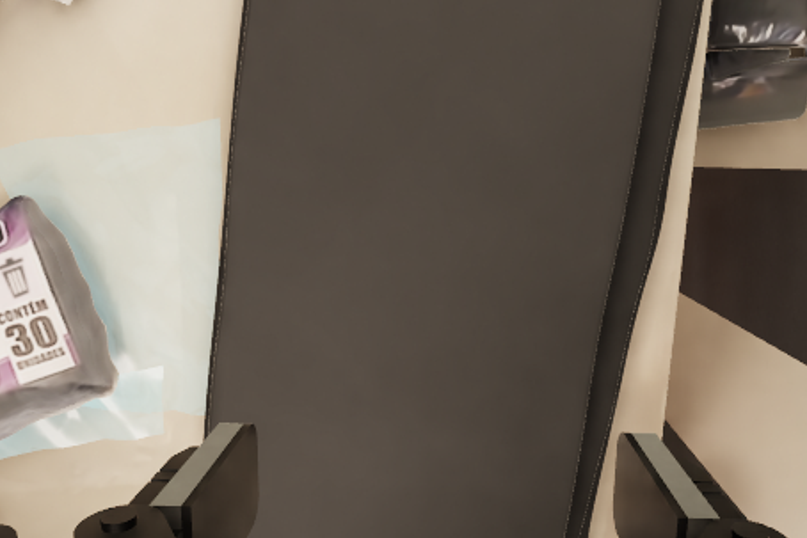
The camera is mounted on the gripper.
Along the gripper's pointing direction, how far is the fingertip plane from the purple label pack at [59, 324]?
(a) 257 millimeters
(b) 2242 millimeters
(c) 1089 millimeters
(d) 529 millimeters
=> a
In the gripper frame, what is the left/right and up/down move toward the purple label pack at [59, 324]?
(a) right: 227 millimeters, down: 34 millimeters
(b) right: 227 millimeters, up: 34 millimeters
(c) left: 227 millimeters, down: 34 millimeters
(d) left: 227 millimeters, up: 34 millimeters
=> c
